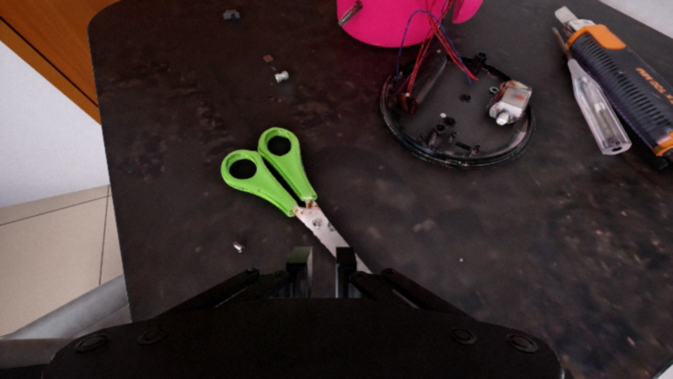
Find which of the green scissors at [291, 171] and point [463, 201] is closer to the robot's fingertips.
the green scissors
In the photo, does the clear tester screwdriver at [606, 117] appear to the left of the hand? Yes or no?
no
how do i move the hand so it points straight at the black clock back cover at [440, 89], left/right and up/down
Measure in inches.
right 3.5 inches; up 4.2 inches
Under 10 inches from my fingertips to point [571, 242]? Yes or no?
yes
